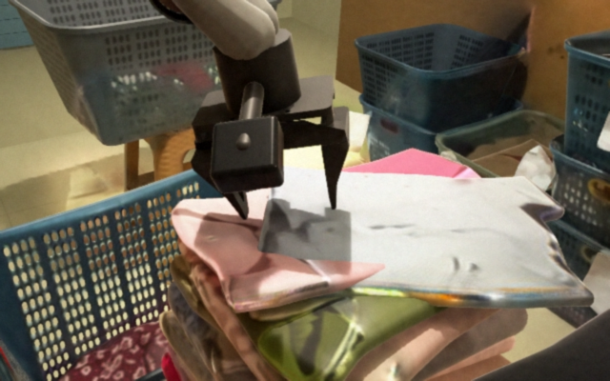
* **depth of the folded pink shirt at (250,277):** 0.41 m.
* **the blue laundry basket at (17,335) depth (from camera):** 0.99 m.
* **sensor-to-folded garment at (492,243) distance:** 0.48 m.
* **farthest of the spot at pixel (278,218) and the spot at pixel (574,363):** The spot at pixel (278,218).
